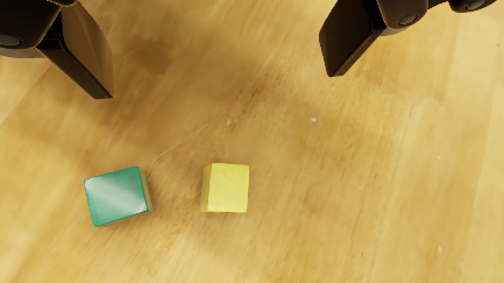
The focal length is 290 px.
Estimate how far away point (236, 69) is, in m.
0.26
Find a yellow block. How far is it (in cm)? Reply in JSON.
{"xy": [231, 190], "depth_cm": 20.2}
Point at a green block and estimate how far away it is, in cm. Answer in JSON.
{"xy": [123, 193], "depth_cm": 19.1}
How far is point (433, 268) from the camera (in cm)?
24.7
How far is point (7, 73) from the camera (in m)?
0.22
